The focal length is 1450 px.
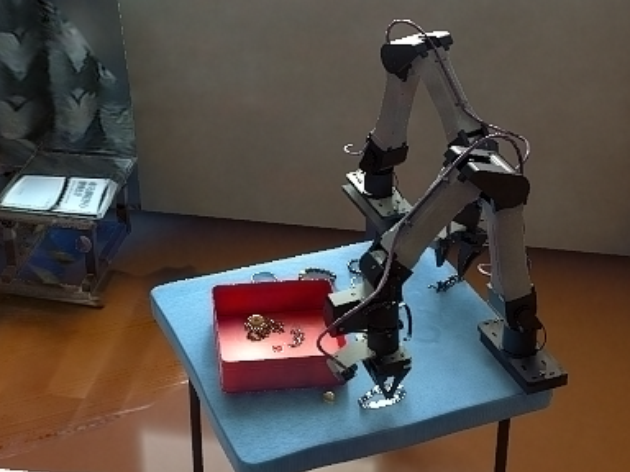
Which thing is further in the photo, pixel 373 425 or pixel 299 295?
pixel 299 295

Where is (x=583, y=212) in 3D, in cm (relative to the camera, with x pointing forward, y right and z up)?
(395.4, 72.3, 6.4)

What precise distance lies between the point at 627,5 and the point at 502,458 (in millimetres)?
1383

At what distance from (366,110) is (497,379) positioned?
1.409 m

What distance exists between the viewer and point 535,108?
12.558 feet

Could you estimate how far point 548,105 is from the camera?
381.6 centimetres

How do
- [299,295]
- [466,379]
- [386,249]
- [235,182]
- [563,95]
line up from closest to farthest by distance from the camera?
[386,249]
[466,379]
[299,295]
[563,95]
[235,182]

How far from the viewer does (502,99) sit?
150.83 inches

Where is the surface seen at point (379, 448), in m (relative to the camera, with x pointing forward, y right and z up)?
(2.552, 0.113, -0.371)

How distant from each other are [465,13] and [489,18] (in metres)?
0.064

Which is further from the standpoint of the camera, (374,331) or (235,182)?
(235,182)

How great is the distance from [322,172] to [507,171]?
5.472 feet

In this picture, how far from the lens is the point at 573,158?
3.879 m

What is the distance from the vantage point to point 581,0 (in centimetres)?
365.6

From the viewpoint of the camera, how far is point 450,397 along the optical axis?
103.04 inches

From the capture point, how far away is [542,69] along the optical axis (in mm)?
3769

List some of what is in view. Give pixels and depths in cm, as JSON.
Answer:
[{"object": "red box", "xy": [266, 372], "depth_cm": 261.2}]

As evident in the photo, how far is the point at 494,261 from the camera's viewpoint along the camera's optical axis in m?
2.536
